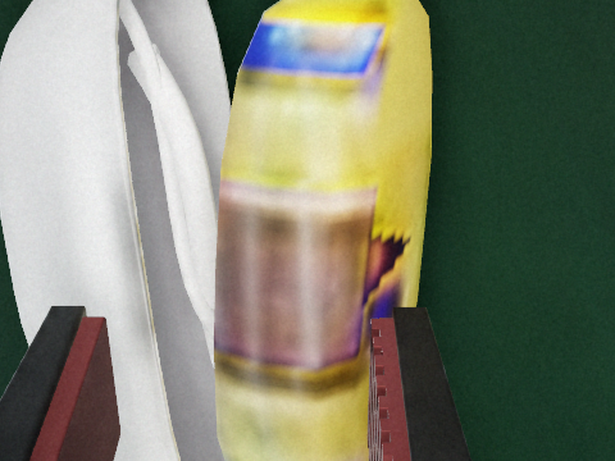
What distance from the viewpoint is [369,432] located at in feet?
0.44

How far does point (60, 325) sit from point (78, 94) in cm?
3.7

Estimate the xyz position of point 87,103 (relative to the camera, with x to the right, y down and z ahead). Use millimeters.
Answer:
(-33, -19, 143)

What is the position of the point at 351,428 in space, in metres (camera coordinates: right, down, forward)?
(0.006, 0.029, 0.139)

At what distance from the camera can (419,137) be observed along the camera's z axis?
0.482 ft

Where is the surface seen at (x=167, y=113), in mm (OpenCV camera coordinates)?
(-22, -18, 151)

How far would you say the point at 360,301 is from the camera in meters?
0.13

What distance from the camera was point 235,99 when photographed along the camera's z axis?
0.428ft

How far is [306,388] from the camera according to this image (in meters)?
0.13

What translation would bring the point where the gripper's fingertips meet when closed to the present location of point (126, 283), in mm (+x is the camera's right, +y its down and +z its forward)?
(-18, -13, 12)

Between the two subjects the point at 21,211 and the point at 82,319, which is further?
the point at 21,211

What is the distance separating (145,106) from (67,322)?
0.188ft

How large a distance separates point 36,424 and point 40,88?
0.06 m

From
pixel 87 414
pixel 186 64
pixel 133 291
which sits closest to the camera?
pixel 87 414

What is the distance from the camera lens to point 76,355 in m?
0.12

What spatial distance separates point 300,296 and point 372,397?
1.7 cm

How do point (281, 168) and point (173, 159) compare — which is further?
point (173, 159)

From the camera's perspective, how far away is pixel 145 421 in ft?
0.50

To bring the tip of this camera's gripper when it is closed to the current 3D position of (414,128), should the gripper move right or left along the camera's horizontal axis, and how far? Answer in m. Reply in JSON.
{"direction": "right", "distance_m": 0.025}

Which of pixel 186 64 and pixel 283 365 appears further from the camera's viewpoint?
pixel 186 64

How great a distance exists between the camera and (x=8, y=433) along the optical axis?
0.357 feet

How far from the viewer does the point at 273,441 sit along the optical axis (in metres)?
0.14

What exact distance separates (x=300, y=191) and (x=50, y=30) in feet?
0.16

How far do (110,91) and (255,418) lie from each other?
5.2cm

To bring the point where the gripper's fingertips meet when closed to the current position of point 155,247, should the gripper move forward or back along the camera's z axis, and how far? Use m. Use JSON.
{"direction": "forward", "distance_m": 0.045}

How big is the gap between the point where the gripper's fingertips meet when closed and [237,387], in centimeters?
0.2

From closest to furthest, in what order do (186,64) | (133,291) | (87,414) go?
(87,414), (133,291), (186,64)
